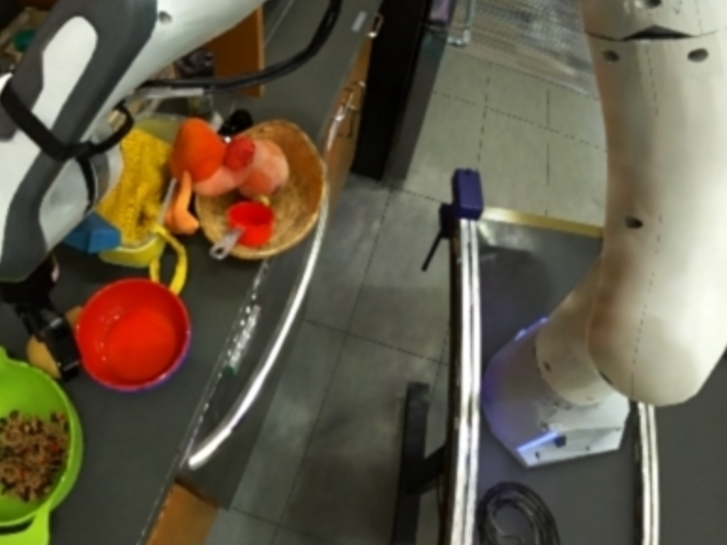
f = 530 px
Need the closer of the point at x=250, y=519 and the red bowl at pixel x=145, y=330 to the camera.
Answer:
red bowl at pixel x=145, y=330
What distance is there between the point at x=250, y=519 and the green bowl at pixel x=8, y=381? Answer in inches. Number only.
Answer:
37.1
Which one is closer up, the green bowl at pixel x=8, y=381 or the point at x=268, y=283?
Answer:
green bowl at pixel x=8, y=381
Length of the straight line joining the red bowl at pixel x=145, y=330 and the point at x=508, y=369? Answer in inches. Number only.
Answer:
17.4
